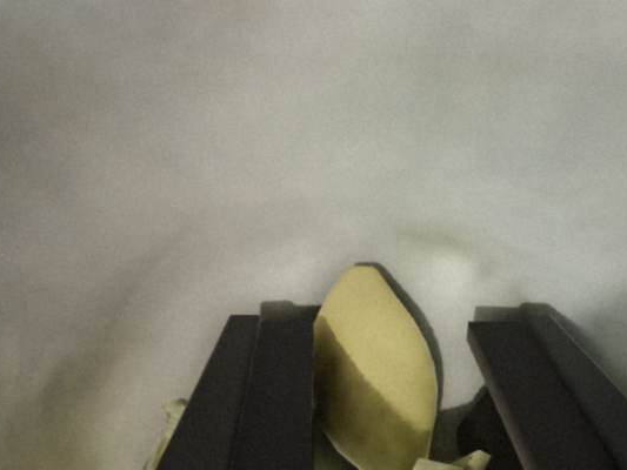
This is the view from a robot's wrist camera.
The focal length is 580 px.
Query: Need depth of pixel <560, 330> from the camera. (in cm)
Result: 8
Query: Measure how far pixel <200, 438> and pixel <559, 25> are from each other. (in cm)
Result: 5
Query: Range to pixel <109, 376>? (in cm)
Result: 8
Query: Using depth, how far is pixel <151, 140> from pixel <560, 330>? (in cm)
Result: 6
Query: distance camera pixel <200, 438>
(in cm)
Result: 6
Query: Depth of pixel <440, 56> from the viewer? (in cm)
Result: 6
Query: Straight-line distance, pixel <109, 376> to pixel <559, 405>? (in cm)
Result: 6
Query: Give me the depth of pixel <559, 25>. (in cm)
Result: 6
